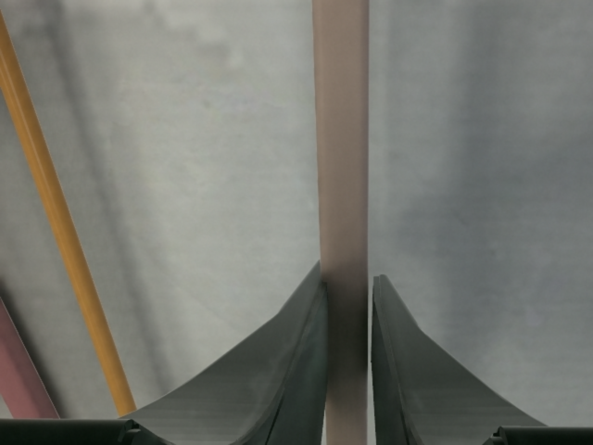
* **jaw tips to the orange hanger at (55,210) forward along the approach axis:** 1.4 centimeters
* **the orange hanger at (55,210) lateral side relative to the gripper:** left
